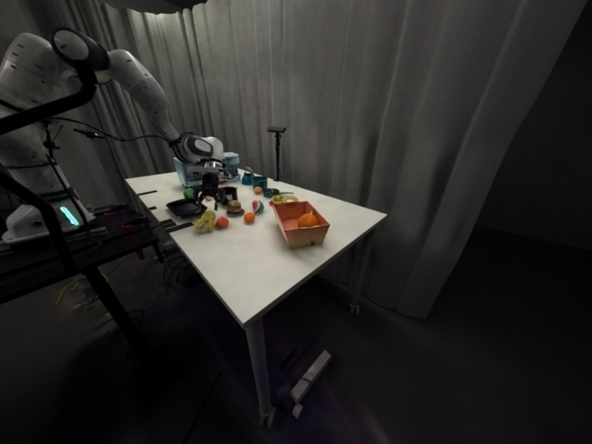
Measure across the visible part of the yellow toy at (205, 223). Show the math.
Real size ≈ 12.2 cm
Opposite edges: (199, 233), (213, 211)
Size in the image = √((213 − 199)² + (233 − 211)²) = 26 px
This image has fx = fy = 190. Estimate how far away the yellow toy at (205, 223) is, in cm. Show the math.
Distance from the camera = focal length × real size / size in the image = 190 × 12.2 / 26 = 89.2 cm
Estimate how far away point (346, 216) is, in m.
1.020
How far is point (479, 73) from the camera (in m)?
0.751
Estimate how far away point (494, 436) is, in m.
0.844
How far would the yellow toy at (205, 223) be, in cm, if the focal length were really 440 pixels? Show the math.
Distance from the camera = focal length × real size / size in the image = 440 × 12.2 / 26 = 206.5 cm
